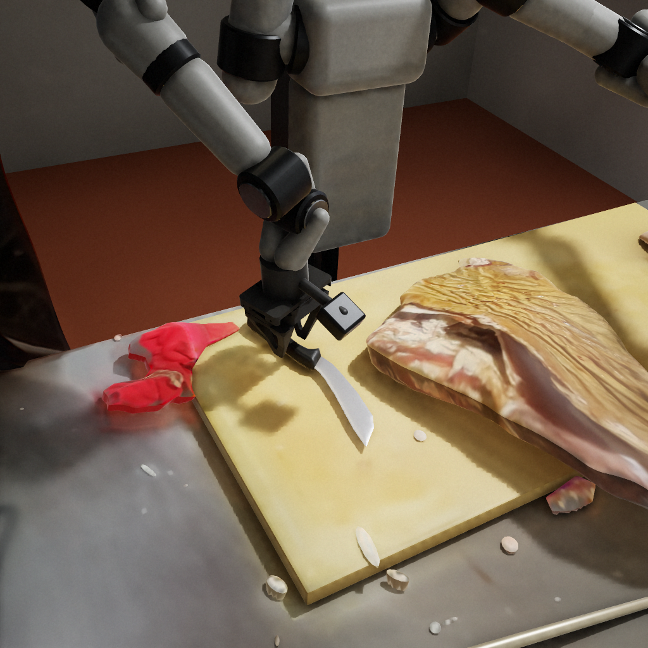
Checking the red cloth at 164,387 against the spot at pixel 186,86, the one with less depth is the spot at pixel 186,86.
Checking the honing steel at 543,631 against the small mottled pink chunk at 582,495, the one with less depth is the honing steel.
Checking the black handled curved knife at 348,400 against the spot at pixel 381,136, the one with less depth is the black handled curved knife at 348,400.
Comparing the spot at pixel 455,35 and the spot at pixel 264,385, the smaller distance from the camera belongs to the spot at pixel 264,385.
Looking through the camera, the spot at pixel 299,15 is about 1004mm away.
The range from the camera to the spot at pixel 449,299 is 1014mm.
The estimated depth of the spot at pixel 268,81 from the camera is 1046mm.
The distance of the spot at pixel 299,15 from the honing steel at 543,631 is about 803mm.
